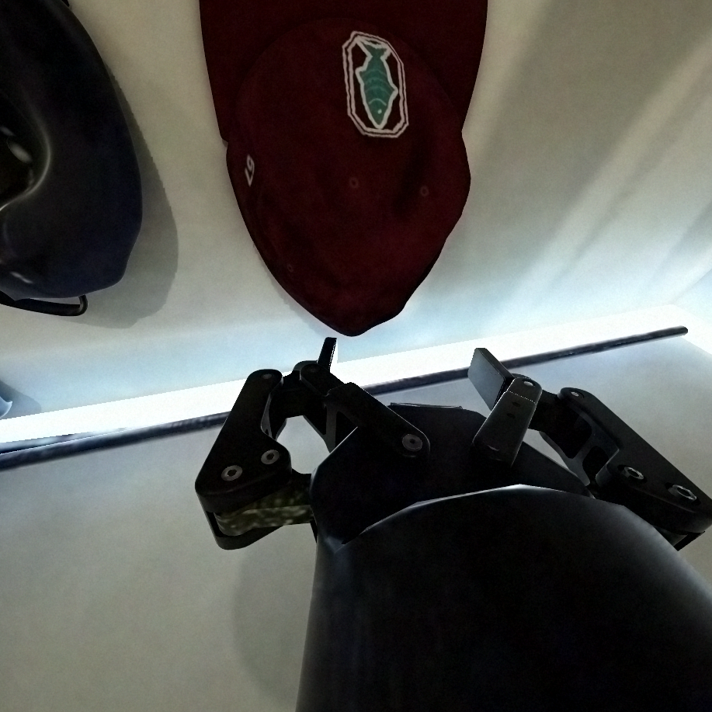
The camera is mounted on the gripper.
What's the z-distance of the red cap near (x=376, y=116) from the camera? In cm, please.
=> 15.1cm.
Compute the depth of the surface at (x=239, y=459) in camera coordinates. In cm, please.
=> 7.1cm.
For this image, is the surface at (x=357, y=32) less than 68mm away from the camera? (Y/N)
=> N.
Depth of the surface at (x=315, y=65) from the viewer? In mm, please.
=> 144mm.
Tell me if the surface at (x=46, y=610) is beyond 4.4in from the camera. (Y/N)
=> Y.
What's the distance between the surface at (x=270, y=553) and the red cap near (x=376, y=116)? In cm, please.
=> 34.4cm.
